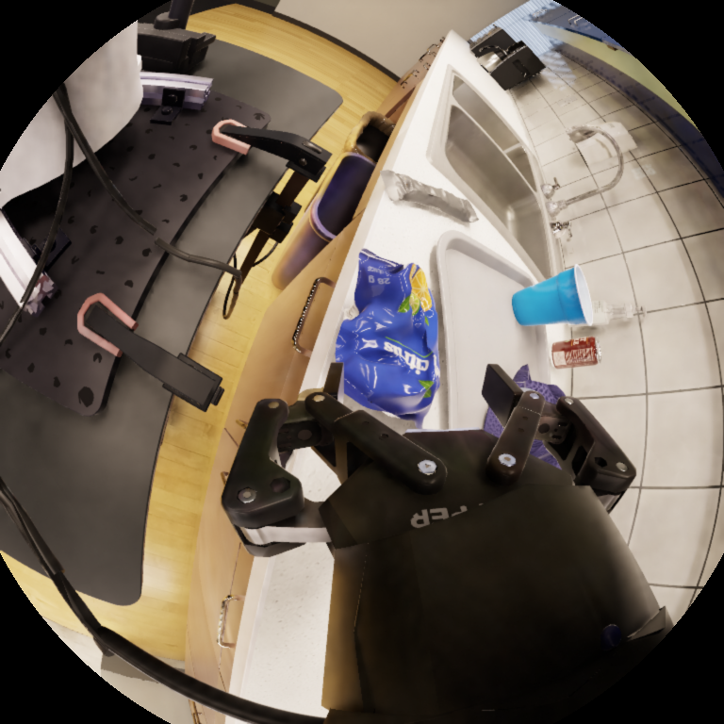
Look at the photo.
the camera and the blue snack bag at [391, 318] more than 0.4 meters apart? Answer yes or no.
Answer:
No
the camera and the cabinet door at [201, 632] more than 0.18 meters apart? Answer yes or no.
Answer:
Yes
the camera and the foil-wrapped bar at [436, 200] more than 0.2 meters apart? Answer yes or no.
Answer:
Yes
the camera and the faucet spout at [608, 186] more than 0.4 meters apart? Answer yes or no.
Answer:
Yes
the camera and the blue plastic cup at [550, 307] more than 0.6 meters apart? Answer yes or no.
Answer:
No
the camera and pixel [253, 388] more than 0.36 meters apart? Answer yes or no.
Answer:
Yes
